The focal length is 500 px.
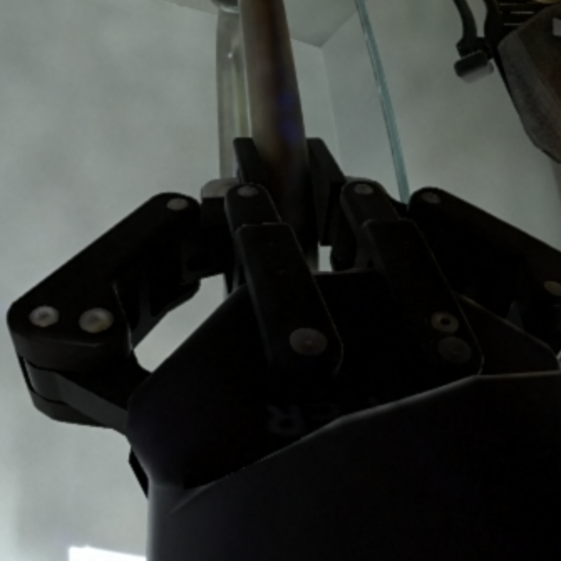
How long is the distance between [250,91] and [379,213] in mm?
73

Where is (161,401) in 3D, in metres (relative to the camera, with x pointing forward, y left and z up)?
(0.076, 0.018, -0.019)

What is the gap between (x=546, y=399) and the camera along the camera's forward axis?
0.154 ft

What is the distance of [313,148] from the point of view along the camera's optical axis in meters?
0.16

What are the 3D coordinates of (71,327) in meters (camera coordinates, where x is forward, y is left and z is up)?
(0.083, 0.036, -0.009)

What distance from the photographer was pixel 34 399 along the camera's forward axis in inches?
3.68

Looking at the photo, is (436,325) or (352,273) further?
(352,273)

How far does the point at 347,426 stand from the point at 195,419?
32 mm

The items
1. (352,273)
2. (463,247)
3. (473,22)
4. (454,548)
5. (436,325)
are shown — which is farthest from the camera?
(473,22)

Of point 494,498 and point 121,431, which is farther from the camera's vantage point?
point 121,431

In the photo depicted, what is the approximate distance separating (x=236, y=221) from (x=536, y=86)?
0.74 metres

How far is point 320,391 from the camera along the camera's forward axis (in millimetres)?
81

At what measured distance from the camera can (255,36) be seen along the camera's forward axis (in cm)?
16.3

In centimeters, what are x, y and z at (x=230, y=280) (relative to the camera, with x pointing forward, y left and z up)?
(13.4, 1.3, 0.0)

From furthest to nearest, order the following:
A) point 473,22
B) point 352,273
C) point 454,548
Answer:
1. point 473,22
2. point 352,273
3. point 454,548

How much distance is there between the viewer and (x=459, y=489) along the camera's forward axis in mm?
40

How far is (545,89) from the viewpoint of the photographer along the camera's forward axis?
671 millimetres

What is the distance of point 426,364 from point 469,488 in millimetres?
42

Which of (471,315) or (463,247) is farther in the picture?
(463,247)

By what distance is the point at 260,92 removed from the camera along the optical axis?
15.8 centimetres

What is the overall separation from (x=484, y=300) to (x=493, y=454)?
0.10m

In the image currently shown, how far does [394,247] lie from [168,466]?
2.46 inches

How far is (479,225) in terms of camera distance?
12.1 centimetres
